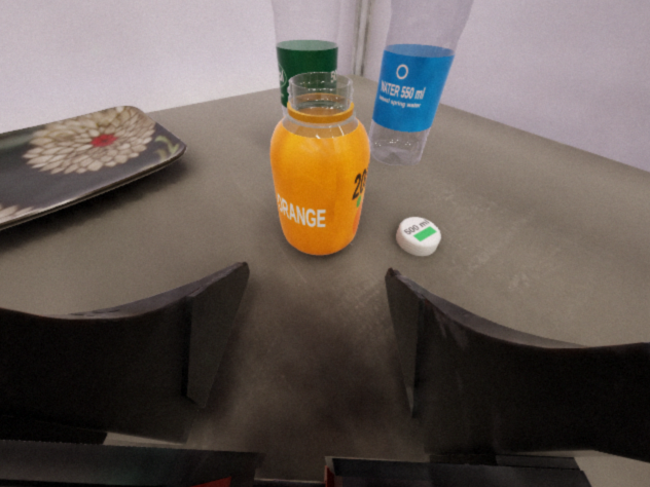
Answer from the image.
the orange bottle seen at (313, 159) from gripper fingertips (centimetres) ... 5.9
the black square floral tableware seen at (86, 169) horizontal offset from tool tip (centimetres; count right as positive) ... -25.3
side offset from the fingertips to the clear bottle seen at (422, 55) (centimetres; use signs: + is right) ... 8.1
